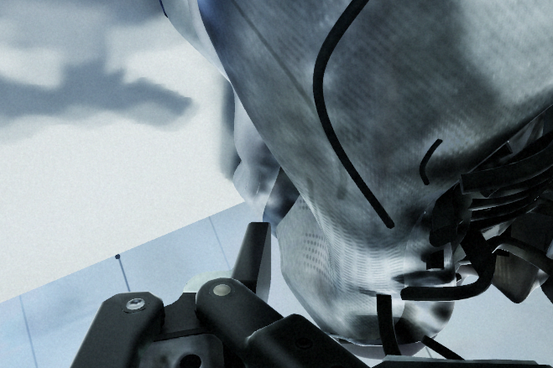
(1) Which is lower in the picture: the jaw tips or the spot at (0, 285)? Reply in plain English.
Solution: In the picture, the spot at (0, 285) appears lower than the jaw tips.
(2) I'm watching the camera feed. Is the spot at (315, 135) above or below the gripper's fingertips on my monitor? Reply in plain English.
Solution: The spot at (315, 135) appears above the gripper's fingertips in the image.
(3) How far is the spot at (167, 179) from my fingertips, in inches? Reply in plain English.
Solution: The separation between the fingertips and the spot at (167, 179) measures 4.2 inches.
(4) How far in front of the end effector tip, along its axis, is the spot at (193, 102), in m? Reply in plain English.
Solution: The spot at (193, 102) lies ahead of the gripper tips, along the gripper axis, by 0.007 metres.
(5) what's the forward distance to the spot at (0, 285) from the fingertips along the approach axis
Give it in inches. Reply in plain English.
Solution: Counting only the direction the gripper points, the spot at (0, 285) is ahead of the jaw tips by 2.3 inches.
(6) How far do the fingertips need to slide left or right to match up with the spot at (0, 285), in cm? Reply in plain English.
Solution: In the left-right direction, the spot at (0, 285) is displaced from the claw by 18.9 centimetres left.
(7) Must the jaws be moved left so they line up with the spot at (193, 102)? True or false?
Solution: True
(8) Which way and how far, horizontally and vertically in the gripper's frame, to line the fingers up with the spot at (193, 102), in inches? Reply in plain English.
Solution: To line the gripper up with the spot at (193, 102) in its own frame, it should move 2.8 inches left and 1.8 inches up.
